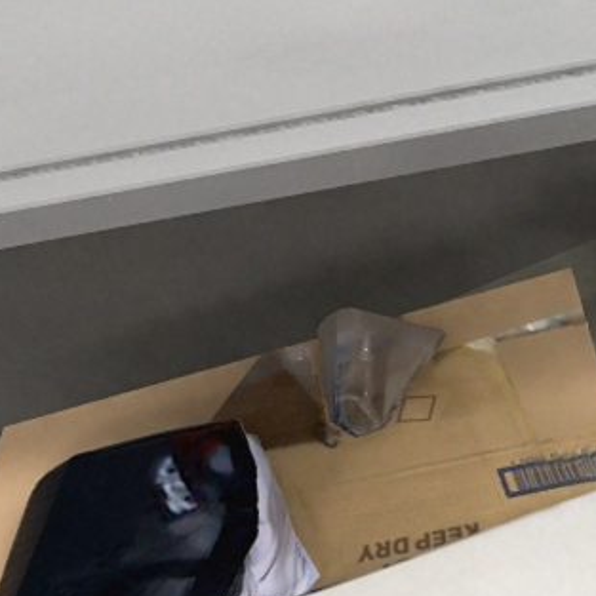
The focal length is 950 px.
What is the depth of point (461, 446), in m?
0.99
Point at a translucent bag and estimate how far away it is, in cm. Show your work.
Position in the image: (355, 389)
Edges: (327, 415), (391, 318)
Size in pixels = sqrt((391 - 327)**2 + (415 - 318)**2) = 116 px
Actual size ~ 12.8 cm
Distance = focal length * actual size / size in pixels = 950 * 12.8 / 116 = 104.8 cm
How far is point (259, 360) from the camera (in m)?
1.07
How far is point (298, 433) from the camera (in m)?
1.01
